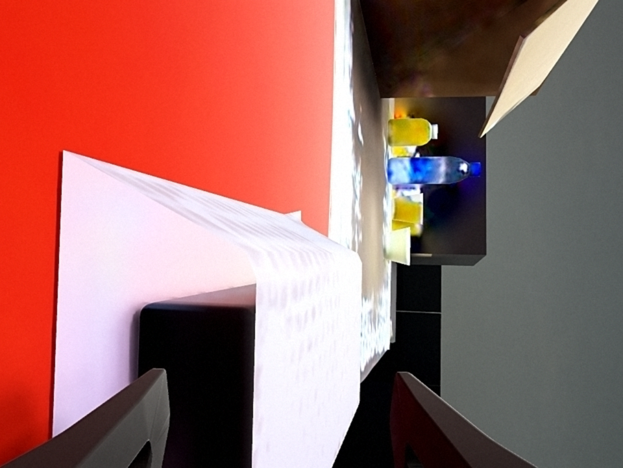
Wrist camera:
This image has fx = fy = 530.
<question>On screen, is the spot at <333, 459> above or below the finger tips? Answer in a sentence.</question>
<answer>The spot at <333, 459> appears below the finger tips in the camera image.</answer>
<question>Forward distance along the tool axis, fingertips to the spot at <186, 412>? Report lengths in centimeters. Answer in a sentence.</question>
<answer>The remaining forward travel before the fingers are even with the spot at <186, 412> is 1.9 cm.</answer>
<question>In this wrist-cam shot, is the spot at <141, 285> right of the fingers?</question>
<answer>No.</answer>
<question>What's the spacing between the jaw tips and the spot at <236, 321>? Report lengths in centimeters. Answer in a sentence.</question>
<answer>The gap between the jaw tips and the spot at <236, 321> is about 3.0 cm.</answer>
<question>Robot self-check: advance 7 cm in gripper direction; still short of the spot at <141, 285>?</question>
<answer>No.</answer>
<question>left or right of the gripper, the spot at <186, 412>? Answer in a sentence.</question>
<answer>Compared with the jaws, the spot at <186, 412> is off to the left.</answer>
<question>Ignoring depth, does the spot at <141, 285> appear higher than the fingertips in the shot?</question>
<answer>Yes.</answer>
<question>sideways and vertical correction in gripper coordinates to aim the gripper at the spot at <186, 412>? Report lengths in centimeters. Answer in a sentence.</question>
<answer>Aligning the claw with the spot at <186, 412> in the gripper's own frame takes 2.6 cm to the left and 2.3 cm down.</answer>
